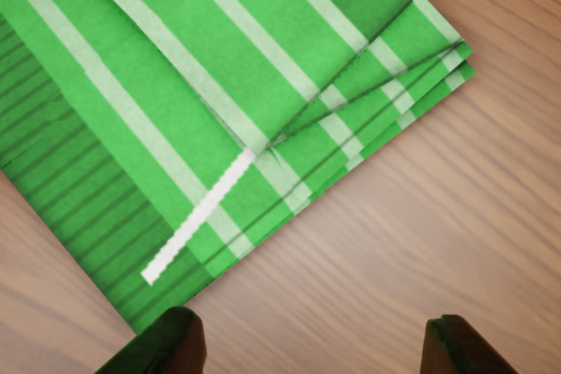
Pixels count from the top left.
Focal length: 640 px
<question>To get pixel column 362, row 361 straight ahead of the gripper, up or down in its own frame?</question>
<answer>down</answer>
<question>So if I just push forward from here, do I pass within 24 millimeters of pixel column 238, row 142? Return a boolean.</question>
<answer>false</answer>
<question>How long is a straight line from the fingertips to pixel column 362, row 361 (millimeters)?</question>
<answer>154 millimeters</answer>
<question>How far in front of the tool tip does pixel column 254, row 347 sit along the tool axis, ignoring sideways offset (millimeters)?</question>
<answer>104 millimeters</answer>
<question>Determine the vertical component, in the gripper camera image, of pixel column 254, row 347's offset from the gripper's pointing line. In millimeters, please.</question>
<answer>down: 106 millimeters</answer>
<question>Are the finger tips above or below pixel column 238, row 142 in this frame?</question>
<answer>below</answer>
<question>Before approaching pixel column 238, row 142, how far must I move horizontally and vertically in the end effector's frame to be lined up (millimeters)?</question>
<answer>left: 30 millimeters, down: 34 millimeters</answer>
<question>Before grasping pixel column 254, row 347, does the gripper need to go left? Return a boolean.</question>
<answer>true</answer>
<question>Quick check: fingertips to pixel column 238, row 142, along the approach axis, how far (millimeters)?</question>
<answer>131 millimeters</answer>
